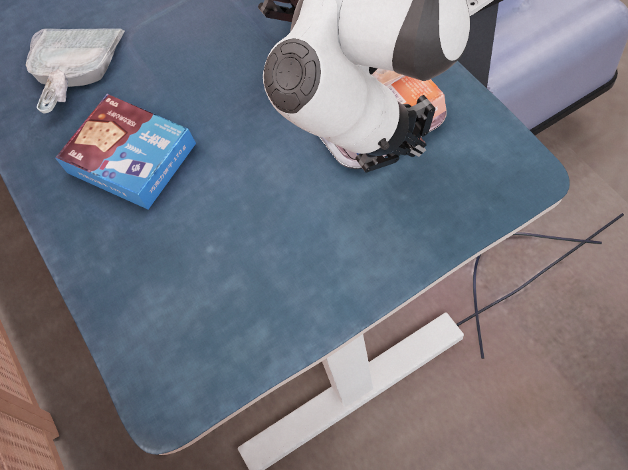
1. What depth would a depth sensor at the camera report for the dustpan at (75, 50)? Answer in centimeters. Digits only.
116.0
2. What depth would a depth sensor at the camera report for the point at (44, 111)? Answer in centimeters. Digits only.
109.9
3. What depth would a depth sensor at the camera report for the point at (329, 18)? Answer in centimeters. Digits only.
69.2
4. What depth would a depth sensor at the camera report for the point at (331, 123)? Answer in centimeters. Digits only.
71.4
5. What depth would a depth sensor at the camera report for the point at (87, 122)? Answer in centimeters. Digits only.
106.1
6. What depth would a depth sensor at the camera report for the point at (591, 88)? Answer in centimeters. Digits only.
167.1
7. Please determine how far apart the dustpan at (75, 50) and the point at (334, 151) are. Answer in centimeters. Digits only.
49.2
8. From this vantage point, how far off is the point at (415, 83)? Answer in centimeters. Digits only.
99.6
